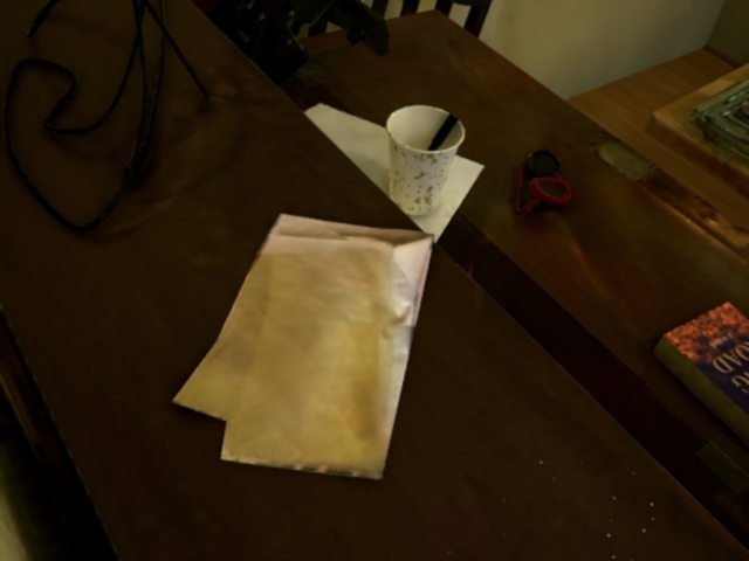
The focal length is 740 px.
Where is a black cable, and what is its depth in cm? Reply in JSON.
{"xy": [143, 150], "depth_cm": 52.3}
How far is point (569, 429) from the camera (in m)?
0.407
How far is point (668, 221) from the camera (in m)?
0.935
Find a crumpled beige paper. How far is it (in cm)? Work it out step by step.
Position in the image: (338, 344)
Endpoints: (224, 323), (407, 364)
Size in the image = √((407 - 224)² + (364 - 323)²) = 188 px
True size ≈ 11.0 cm
Distance from the camera = focal length × true size / size in the image = 740 × 11.0 / 188 = 43.3 cm
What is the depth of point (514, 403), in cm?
41.6
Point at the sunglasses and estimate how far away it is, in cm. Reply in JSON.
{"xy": [538, 159], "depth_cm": 98.3}
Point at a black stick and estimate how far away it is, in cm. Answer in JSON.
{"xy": [440, 138], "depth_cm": 84.2}
